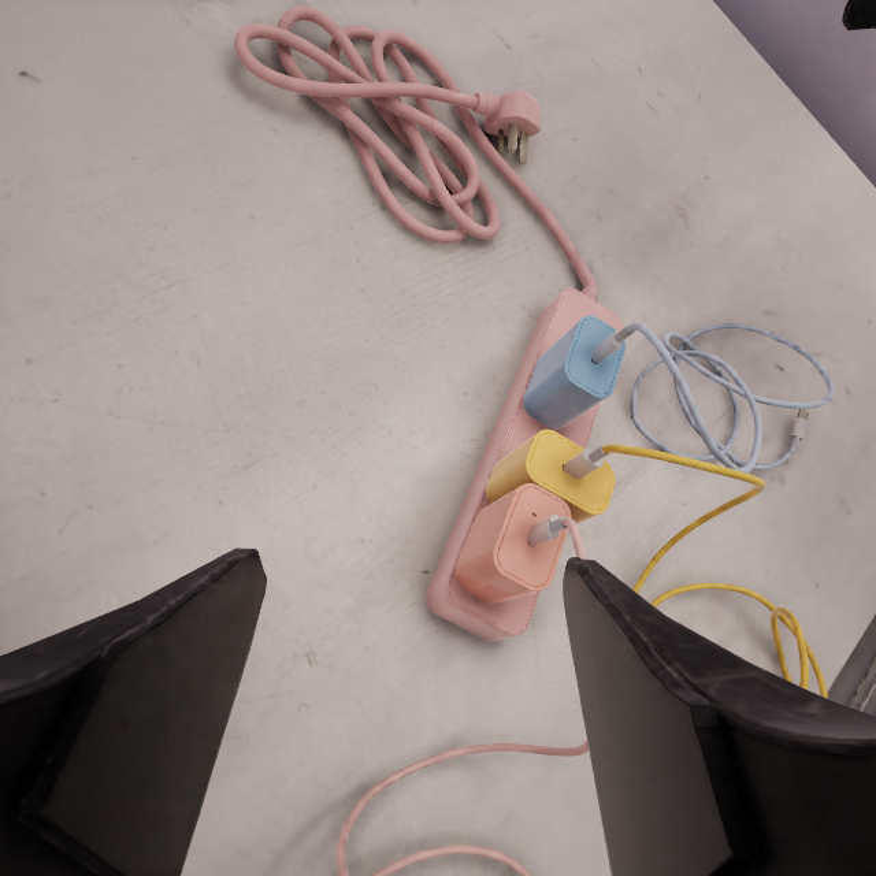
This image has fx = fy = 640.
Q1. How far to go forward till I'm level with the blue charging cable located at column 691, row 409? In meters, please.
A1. About 0.115 m along the axis.

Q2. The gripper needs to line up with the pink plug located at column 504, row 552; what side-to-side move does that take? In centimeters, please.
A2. Should be 3.2 cm right.

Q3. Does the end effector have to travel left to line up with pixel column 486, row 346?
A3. No

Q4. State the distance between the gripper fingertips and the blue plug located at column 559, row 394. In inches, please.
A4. 7.2 in from the fingertips.

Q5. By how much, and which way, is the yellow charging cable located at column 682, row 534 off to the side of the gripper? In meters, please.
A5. My estimate is 0.131 m right.

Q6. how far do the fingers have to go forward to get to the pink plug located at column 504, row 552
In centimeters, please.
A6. The pink plug located at column 504, row 552: 6.5 cm.

